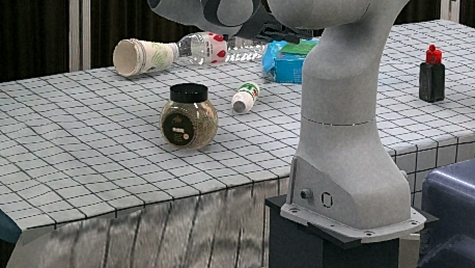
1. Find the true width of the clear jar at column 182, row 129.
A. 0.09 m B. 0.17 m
A
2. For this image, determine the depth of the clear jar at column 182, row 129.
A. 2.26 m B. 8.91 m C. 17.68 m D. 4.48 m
A
